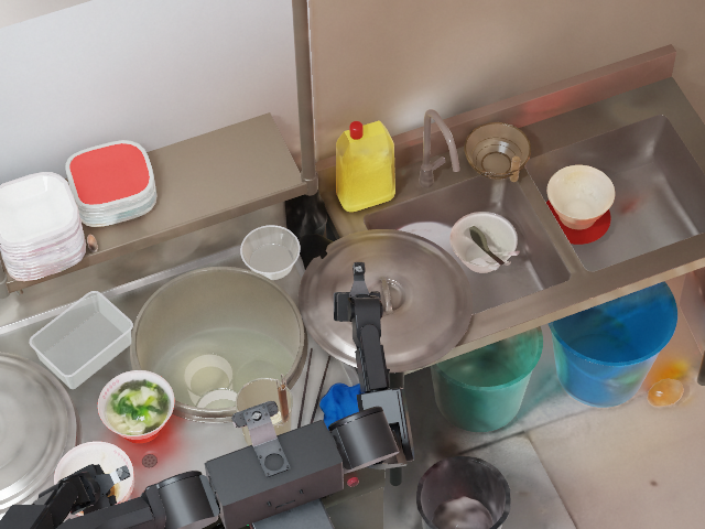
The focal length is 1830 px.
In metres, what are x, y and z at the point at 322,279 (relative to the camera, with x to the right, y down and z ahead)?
(-0.075, 0.037, 4.521)

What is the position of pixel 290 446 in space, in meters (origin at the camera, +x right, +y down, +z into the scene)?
(-0.127, 0.371, 3.726)

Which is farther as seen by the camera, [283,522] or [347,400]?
[347,400]

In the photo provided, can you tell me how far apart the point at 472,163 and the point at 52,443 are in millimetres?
1287

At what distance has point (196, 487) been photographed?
3.685m

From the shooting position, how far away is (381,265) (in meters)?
4.547

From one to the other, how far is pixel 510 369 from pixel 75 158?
1.649 metres

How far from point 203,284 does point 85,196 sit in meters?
0.536

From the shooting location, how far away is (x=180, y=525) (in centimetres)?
365.0

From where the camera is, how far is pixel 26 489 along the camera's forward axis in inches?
164.79

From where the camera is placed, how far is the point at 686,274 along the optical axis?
5.272 meters

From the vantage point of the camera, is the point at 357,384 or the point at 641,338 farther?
the point at 641,338

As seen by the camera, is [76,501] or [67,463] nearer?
[76,501]

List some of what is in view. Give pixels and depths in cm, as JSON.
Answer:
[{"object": "translucent rectangular box", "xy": [90, 338], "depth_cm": 447.6}, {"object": "bowl", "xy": [566, 186], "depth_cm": 485.7}, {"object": "strainer basket", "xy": [487, 155], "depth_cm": 479.0}, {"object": "yellow plastic jug", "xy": [354, 152], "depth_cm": 450.3}]

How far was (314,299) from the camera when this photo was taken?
448.7cm

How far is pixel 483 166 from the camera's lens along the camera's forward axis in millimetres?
4765

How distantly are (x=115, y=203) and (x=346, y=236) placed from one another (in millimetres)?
716

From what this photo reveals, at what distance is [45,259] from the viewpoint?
401.4 centimetres
